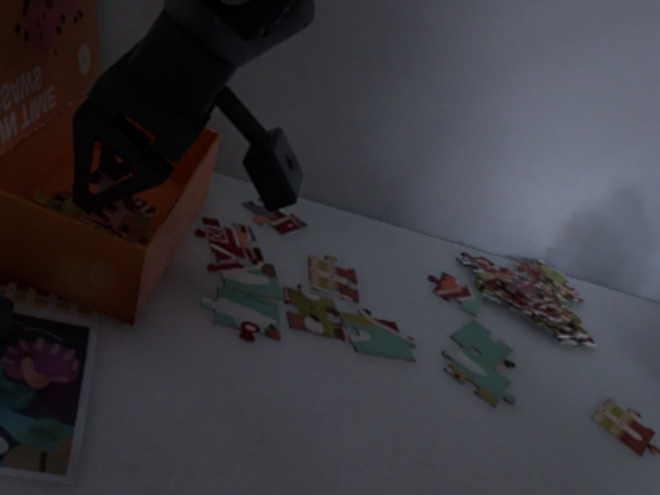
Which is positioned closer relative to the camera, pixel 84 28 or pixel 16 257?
pixel 16 257

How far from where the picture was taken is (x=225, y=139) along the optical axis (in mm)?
670

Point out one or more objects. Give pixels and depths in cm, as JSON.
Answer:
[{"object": "orange puzzle box", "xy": [7, 52], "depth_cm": 42.5}]

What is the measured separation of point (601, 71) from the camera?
70.5 cm

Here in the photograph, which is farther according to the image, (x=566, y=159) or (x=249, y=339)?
(x=566, y=159)

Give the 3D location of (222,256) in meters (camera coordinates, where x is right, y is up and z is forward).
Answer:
(-0.088, -0.007, 0.558)

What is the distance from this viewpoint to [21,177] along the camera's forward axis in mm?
487

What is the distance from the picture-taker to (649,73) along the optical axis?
0.72 meters

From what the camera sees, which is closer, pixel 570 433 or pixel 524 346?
pixel 570 433

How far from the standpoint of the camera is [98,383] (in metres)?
0.39

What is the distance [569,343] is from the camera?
0.69m

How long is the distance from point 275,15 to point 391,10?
0.30 m

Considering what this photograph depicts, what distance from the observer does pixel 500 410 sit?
549 millimetres

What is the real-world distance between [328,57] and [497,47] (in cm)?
16.1

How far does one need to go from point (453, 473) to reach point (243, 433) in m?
0.15

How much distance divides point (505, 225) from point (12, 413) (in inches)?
22.89

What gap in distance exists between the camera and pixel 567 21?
26.36 inches

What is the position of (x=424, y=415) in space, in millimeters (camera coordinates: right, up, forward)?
(67, -121, 503)
